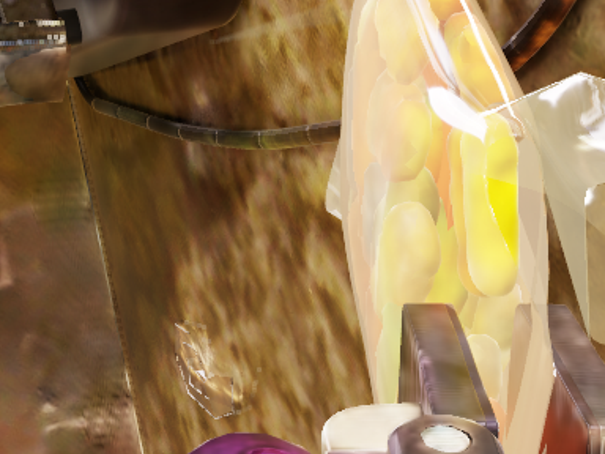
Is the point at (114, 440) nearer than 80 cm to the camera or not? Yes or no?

yes

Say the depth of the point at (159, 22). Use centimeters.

37.1 cm

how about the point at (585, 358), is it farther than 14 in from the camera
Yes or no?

no

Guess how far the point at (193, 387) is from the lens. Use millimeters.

494 mm

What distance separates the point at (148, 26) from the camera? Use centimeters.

37.1 cm

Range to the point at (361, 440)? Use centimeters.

13.6 cm

